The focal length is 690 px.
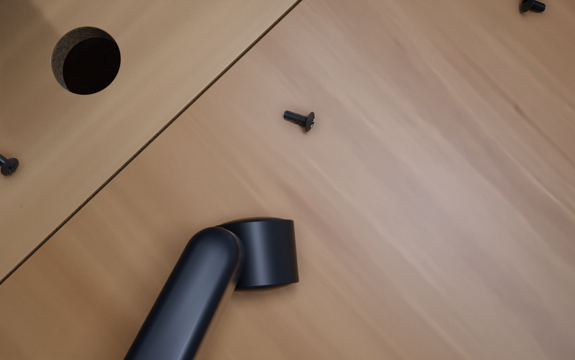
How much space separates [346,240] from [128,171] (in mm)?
166

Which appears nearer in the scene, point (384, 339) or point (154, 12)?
point (384, 339)

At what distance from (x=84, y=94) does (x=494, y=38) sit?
944 millimetres

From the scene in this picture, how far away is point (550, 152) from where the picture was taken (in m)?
0.50

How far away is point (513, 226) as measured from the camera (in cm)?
49.3

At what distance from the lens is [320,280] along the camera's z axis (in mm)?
492

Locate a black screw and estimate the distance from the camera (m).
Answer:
(5, 163), 0.495 m

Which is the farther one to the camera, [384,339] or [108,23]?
[108,23]

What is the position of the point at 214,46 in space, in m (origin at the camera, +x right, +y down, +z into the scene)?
(-0.055, -0.099, 0.516)

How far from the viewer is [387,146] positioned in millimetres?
503

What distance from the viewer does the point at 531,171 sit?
497mm

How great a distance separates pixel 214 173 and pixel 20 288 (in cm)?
16.2

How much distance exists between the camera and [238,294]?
49.3cm

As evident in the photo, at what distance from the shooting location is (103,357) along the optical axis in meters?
0.49

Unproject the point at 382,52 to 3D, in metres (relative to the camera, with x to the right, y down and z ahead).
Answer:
(0.070, -0.094, 0.511)

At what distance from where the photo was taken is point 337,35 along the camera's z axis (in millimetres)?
514

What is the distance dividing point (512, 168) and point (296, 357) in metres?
0.20
